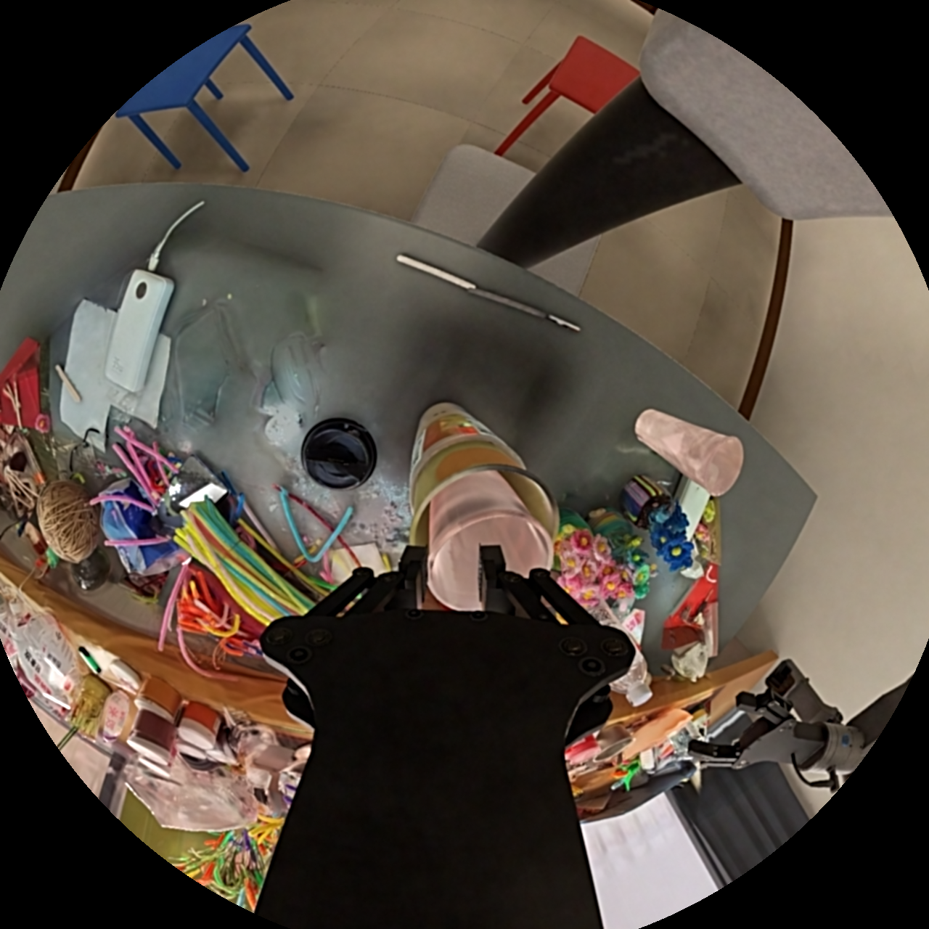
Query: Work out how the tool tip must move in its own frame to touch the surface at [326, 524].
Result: It's 16.5 centimetres left, 8.5 centimetres down and 24.4 centimetres forward in the gripper's frame.
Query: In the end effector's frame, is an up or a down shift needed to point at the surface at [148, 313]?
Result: Move up.
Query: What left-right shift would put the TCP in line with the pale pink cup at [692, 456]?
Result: Close to 25.9 centimetres right.
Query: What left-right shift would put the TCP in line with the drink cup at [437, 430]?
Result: Close to 1.6 centimetres left.
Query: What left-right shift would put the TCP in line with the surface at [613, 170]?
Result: Close to 14.4 centimetres right.
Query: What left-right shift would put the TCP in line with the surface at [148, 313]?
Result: Close to 36.4 centimetres left.
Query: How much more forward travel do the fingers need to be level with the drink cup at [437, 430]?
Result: The drink cup at [437, 430]: 12.6 centimetres.
